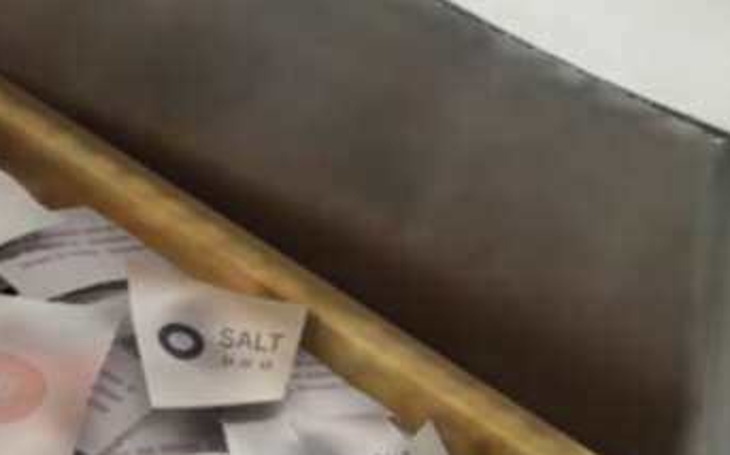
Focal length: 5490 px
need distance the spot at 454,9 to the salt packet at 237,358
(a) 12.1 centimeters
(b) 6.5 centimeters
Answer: b
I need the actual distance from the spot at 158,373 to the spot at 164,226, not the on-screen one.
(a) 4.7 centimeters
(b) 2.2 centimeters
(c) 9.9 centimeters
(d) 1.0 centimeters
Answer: a
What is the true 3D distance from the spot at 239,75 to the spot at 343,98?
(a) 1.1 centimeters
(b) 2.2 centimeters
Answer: b
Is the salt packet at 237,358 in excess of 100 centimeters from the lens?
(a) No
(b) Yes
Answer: a
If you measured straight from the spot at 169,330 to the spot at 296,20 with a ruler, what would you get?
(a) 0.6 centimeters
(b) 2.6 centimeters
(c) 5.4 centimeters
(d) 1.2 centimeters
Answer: c
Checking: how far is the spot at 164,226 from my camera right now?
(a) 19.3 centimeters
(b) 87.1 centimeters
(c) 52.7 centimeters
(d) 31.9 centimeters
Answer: b
